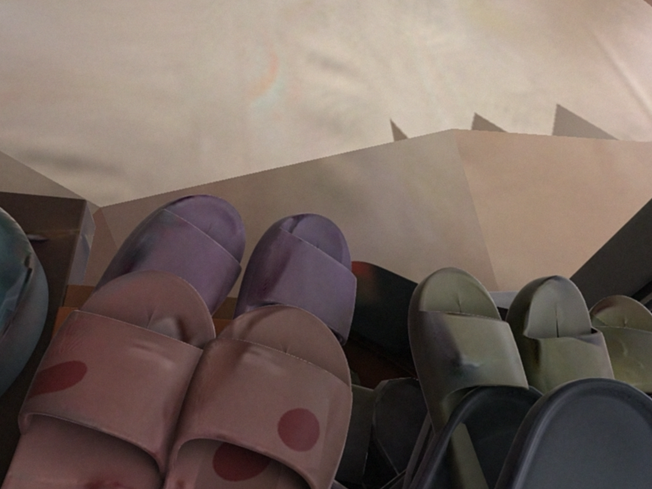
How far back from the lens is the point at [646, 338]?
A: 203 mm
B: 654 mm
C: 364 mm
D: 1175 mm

B

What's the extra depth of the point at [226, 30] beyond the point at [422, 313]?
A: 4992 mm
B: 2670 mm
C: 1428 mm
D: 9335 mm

C

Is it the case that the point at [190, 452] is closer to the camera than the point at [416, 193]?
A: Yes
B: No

A

